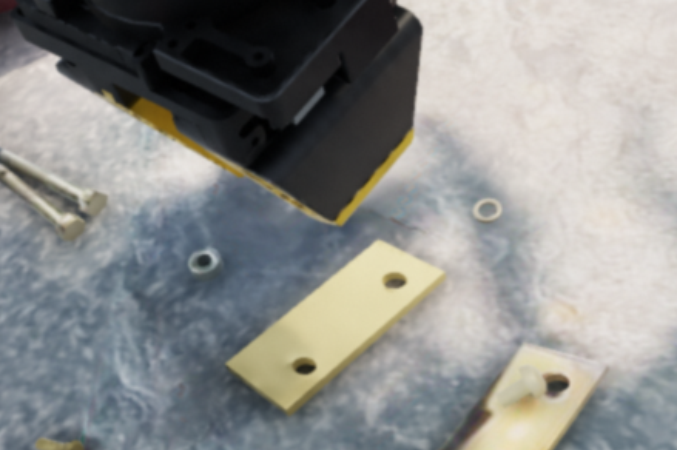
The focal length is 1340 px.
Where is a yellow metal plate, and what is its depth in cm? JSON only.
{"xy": [267, 364], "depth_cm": 41.4}
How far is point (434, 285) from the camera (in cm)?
42.8
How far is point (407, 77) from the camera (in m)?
0.35
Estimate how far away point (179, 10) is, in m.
0.30
